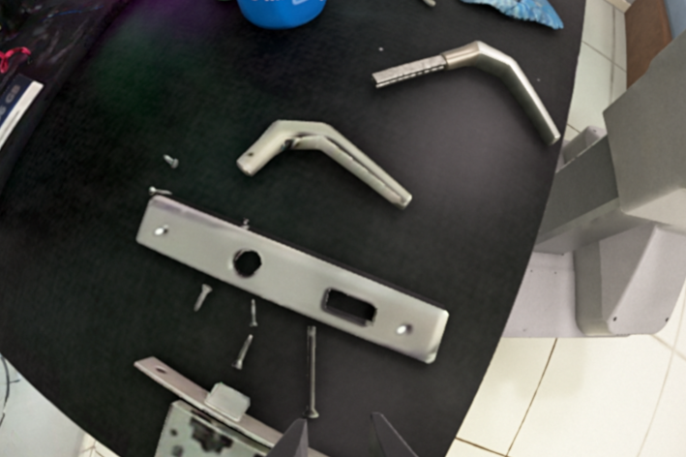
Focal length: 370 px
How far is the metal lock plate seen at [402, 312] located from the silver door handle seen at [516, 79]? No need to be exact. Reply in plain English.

Roughly 7 inches in a straight line.

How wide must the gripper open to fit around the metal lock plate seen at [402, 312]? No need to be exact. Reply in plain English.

1 inch

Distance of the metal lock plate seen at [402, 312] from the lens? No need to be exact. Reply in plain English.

8 inches.

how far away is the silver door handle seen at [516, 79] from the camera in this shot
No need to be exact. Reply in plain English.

About 8 inches from the camera.

